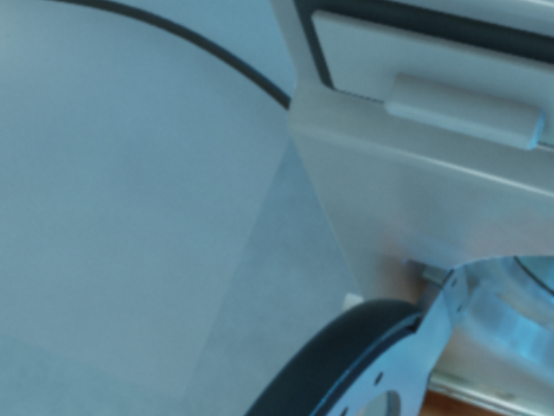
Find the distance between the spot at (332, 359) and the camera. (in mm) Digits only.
439
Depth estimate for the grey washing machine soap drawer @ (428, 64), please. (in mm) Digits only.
340
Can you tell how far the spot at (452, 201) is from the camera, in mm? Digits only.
414
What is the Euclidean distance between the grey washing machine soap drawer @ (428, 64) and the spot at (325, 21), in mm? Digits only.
35
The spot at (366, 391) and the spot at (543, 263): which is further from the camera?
spot at (543, 263)
